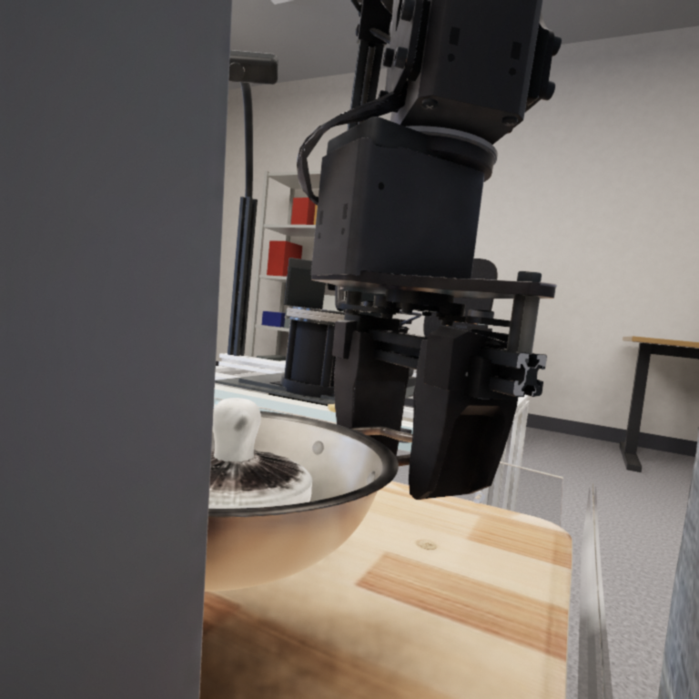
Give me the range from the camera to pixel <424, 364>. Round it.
14 cm
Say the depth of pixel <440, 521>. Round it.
23 cm
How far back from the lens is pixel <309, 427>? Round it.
18 cm
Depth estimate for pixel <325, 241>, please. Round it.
15 cm
